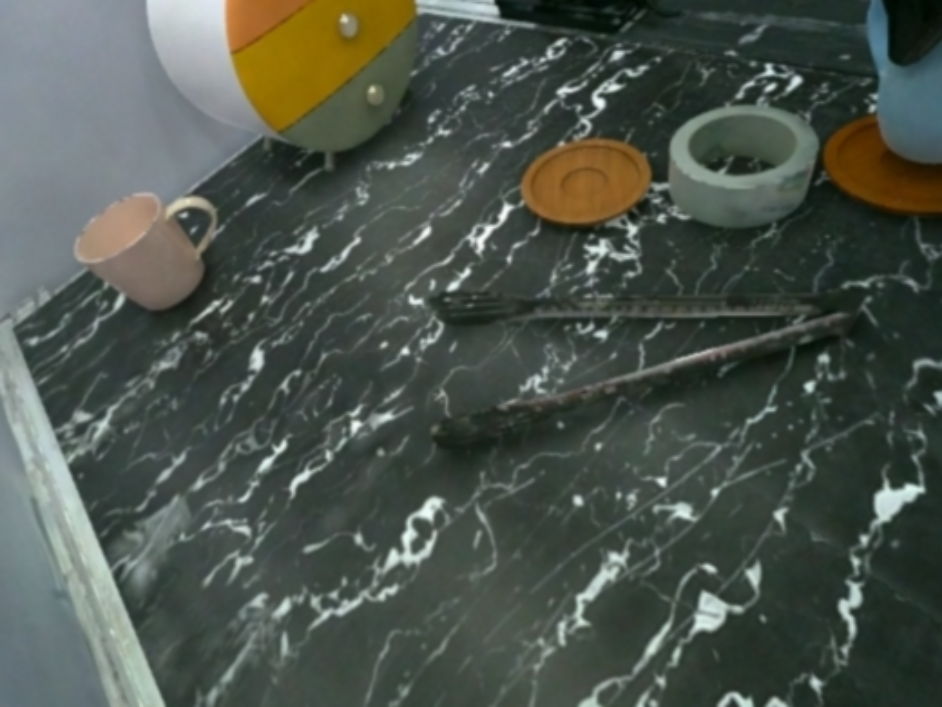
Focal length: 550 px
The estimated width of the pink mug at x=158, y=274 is 12 centimetres.
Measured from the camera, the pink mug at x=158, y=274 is 54 centimetres away.
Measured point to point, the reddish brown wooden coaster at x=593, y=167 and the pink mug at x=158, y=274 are 42 centimetres apart.
